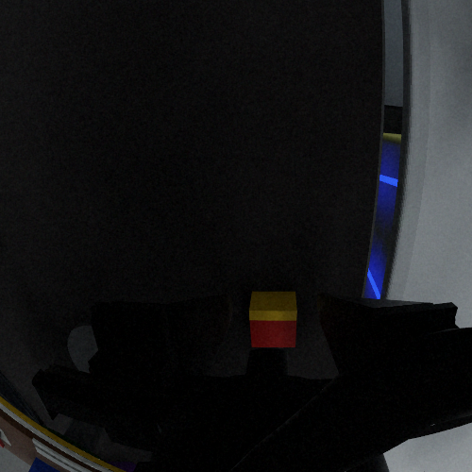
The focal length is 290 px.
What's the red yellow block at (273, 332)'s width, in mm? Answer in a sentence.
The breadth of the red yellow block at (273, 332) is about 26 millimeters.
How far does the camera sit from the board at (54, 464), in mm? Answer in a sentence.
The distance from the camera to the board at (54, 464) is 90 millimeters.
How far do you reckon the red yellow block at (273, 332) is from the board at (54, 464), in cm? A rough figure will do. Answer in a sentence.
The vector from the red yellow block at (273, 332) to the board at (54, 464) has a length of 16 centimeters.
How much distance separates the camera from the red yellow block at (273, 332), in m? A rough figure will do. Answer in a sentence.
The distance between the lens and the red yellow block at (273, 332) is 0.16 meters.
